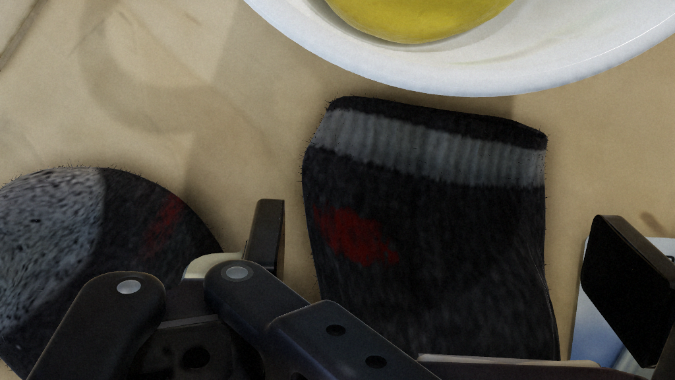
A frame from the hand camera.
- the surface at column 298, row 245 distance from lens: 20 cm.
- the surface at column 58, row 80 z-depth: 19 cm.
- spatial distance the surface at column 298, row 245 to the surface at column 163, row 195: 4 cm.
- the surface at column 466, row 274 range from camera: 17 cm.
